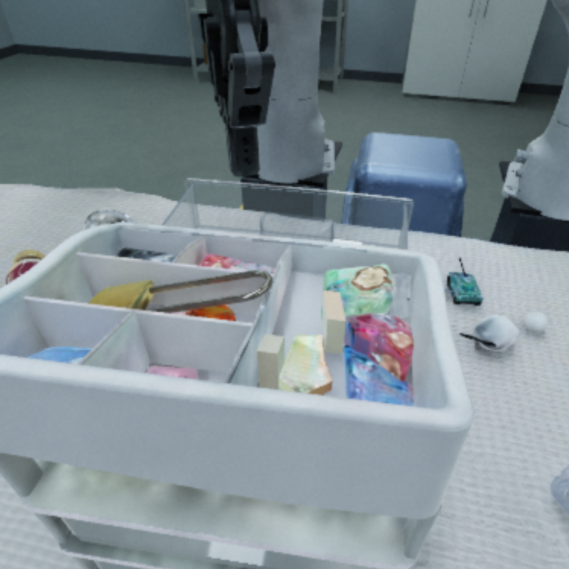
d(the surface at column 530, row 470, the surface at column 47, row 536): 406 millimetres
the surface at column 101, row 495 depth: 246 millimetres
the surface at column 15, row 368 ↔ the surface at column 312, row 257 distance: 178 millimetres
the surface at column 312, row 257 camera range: 294 millimetres
